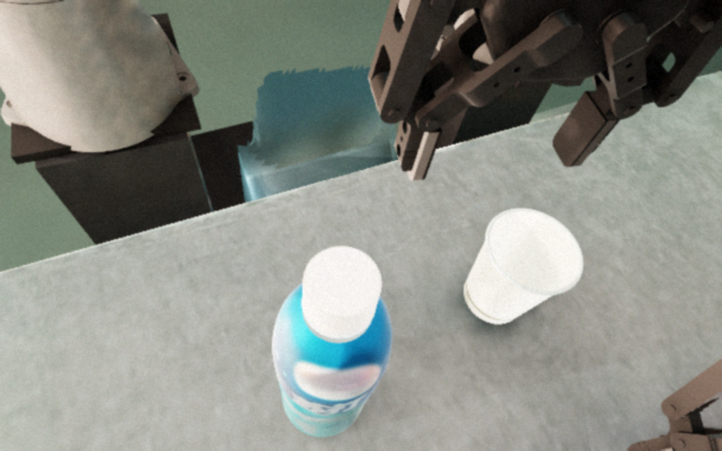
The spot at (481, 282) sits 33.7 cm from the camera.
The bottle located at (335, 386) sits 18.7 cm from the camera.
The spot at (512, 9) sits 14.8 cm from the camera.
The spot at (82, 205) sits 46.8 cm from the camera.
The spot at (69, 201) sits 45.6 cm from the camera.
